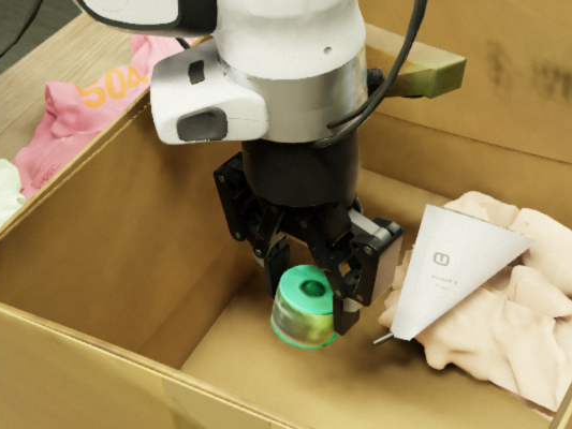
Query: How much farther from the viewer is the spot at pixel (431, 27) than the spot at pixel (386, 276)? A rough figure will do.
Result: Estimated 20 cm.
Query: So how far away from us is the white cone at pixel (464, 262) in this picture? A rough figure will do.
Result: It's roughly 99 cm from the lens.
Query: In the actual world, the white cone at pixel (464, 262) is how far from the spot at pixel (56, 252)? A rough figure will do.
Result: Estimated: 30 cm.
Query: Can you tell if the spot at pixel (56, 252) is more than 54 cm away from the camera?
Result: Yes
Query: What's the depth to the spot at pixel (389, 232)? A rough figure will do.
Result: I'd estimate 86 cm.
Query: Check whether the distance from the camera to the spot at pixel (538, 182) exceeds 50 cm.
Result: Yes
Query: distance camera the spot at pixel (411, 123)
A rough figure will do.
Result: Its depth is about 116 cm.
